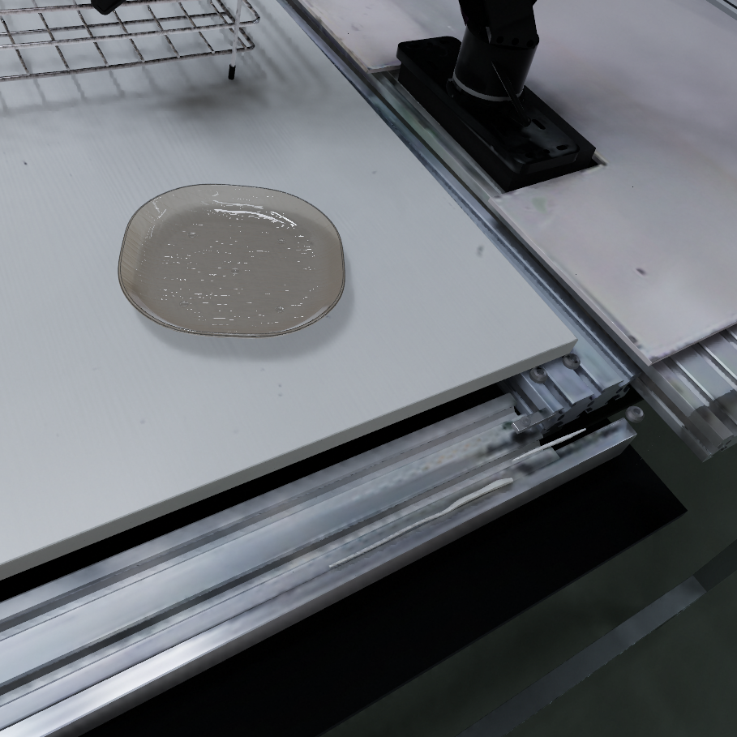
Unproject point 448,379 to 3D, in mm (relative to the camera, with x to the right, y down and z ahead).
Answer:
(52, 7, 457)

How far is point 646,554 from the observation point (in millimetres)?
1266

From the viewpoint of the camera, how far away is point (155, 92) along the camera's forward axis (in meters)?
0.609

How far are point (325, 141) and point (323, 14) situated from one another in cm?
21.5

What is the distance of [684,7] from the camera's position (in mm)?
869

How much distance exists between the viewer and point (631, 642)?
3.203 ft

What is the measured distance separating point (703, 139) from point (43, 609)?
2.210 feet

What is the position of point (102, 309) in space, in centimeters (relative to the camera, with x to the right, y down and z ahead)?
(-16.9, -3.8, 45.3)

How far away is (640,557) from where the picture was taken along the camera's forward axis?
1260 millimetres

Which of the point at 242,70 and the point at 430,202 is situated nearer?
the point at 430,202

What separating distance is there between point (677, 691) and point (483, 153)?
95.3cm

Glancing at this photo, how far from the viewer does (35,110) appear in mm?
569

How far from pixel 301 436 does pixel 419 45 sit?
0.440 meters

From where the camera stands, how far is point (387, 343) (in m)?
0.469

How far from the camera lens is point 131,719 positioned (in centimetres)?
38.9

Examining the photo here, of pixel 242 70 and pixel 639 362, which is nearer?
pixel 639 362

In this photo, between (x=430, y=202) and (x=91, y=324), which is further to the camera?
(x=430, y=202)
